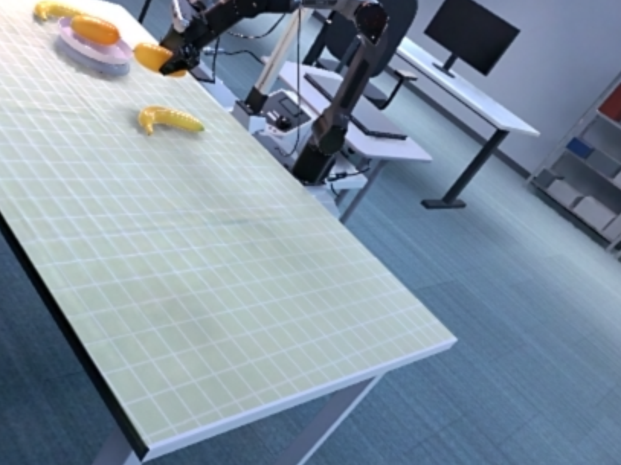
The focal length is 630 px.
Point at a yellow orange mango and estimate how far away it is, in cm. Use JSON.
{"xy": [150, 55], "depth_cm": 133.3}
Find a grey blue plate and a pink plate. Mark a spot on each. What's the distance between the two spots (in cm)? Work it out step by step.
Grey blue plate: at (116, 67), depth ≈ 146.9 cm
Pink plate: at (110, 54), depth ≈ 149.8 cm
Difference in the image plane ≈ 4.7 cm
Depth difference = 149.8 - 146.9 = 2.9 cm
Total distance = √(difference in the image plane² + depth difference²) = √(4.7² + 2.9²) = 5.5 cm
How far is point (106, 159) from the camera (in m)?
1.150
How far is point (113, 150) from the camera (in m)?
1.191
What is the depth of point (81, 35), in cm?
147.3
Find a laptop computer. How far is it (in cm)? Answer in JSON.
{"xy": [365, 122], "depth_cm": 191.6}
